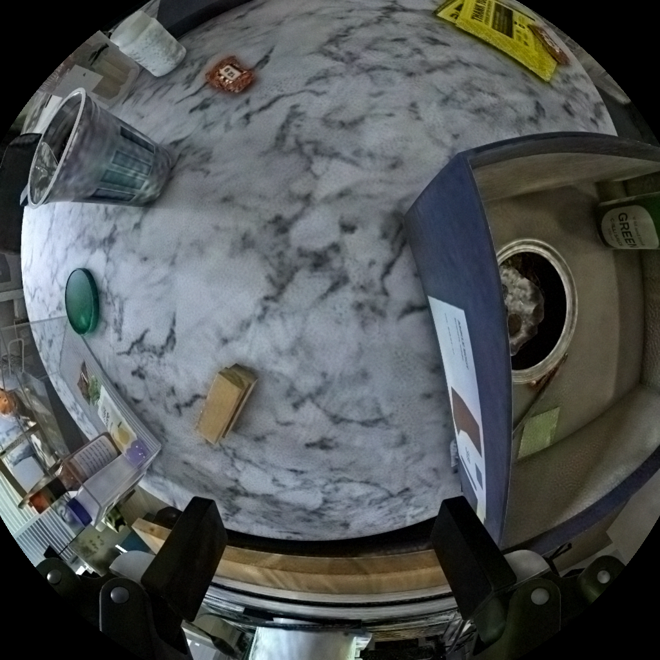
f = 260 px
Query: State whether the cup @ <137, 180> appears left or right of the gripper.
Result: left
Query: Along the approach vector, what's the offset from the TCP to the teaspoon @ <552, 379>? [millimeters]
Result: 108 millimeters
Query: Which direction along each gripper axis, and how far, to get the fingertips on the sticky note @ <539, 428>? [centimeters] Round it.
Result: right by 21 centimeters, down by 5 centimeters, forward by 12 centimeters
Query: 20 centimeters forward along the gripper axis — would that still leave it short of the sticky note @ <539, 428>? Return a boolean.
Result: false
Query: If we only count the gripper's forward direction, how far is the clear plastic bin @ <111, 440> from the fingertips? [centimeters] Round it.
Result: 12 centimeters
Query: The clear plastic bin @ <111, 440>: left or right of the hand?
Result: left
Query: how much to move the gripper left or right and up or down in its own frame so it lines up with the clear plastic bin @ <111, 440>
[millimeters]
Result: left by 246 millimeters, down by 78 millimeters
